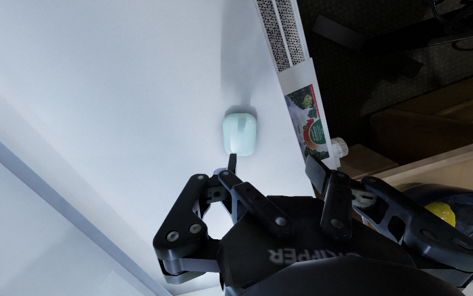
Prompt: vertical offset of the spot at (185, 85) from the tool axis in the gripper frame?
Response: The gripper's vertical error to the spot at (185, 85), expressed in its own frame, is 0.07m up.

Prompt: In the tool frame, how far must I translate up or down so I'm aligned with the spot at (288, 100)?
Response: For the arm to point straight at the spot at (288, 100), its up/down shift in gripper coordinates is 0.04m up.

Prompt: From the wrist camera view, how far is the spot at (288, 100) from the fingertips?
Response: The separation between the fingertips and the spot at (288, 100) measures 0.24m.

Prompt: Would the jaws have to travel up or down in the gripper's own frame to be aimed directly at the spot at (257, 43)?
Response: To aim directly at the spot at (257, 43), the end effector must shift, in its own frame, up.

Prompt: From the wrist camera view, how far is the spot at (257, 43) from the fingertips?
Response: The separation between the fingertips and the spot at (257, 43) measures 0.13m.

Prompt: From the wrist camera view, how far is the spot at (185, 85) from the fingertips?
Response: The separation between the fingertips and the spot at (185, 85) measures 0.14m.

